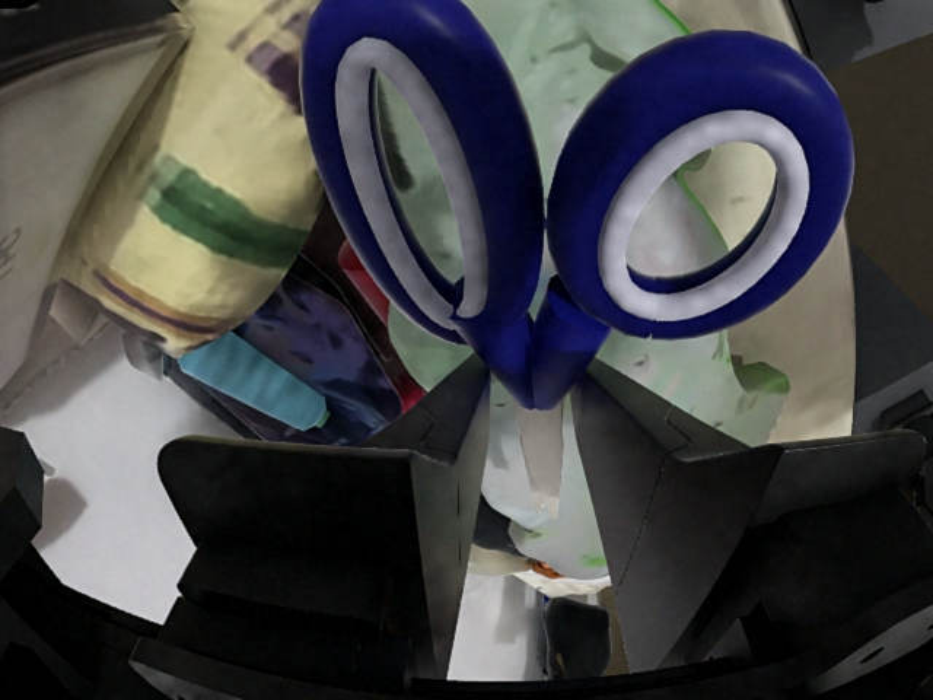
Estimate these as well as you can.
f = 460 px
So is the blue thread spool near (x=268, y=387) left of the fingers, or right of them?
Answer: Left, judging by the image.
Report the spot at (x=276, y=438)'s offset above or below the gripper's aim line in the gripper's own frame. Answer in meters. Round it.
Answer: Go 0.15 meters down.
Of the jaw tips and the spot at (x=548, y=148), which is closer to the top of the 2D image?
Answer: The spot at (x=548, y=148) is closer to the top edge than the jaw tips.
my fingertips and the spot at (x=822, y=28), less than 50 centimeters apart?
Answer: yes
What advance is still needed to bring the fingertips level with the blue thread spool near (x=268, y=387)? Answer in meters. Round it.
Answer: 0.14 meters or so.
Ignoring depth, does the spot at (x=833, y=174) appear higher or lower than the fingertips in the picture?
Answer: The spot at (x=833, y=174) is higher in the picture.
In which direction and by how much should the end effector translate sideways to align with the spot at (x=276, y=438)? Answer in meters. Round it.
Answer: 0.17 meters left.
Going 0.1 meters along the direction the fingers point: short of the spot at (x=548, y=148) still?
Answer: no
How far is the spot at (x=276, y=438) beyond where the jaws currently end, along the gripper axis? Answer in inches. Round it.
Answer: Something like 6 inches.
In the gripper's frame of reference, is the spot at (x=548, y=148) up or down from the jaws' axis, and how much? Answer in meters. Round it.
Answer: Move the gripper 0.05 meters up.
